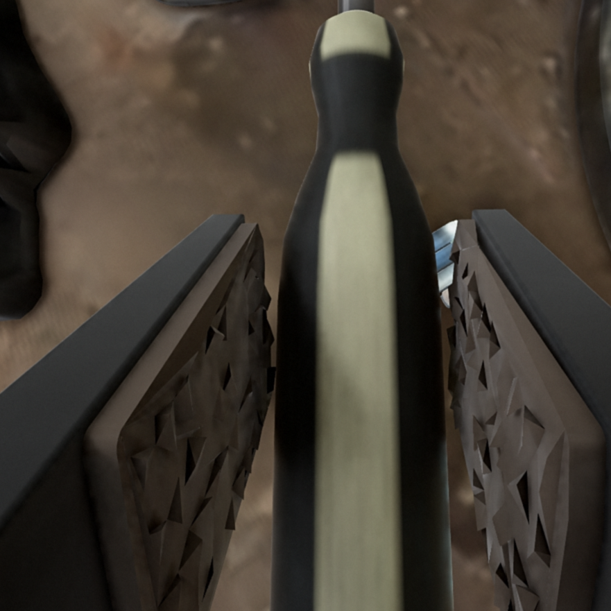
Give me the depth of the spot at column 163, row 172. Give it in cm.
16.0

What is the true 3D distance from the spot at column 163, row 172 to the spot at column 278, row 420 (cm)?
10.8

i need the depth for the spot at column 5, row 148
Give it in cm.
15.6

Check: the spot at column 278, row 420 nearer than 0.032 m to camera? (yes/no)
No

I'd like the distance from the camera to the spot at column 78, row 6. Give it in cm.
16.9

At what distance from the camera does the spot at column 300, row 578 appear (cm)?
6.4

